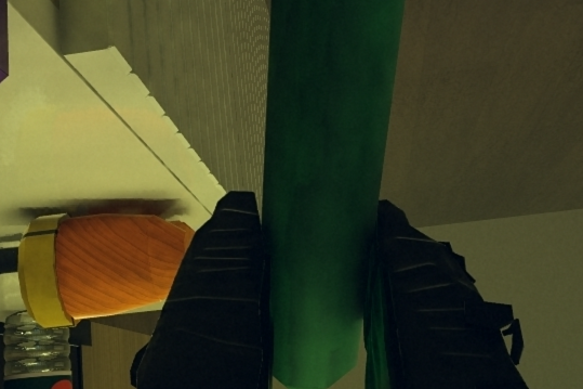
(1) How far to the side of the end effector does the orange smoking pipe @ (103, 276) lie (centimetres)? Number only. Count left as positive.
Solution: 8.0
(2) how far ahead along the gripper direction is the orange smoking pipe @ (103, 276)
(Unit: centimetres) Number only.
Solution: 25.1
